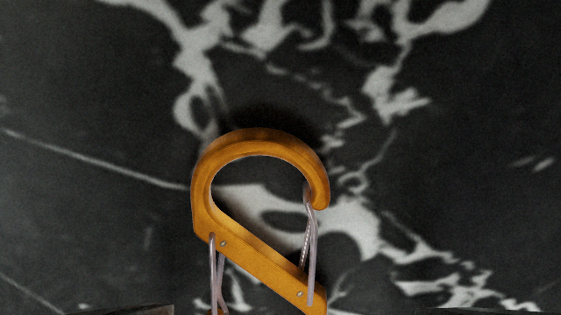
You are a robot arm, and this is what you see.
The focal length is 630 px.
where's pixel (39,153) from the tool tip, lateral vertical and depth
Roughly is fine. 4 cm left, 2 cm up, 1 cm forward.
Give the two-axis move, ignoring depth, that centers the gripper on pixel (348,112). Roughly is fine. 1 cm right, 3 cm up.
How far to the side of the end effector does pixel (412,246) lie? Roughly is fine. 2 cm right.
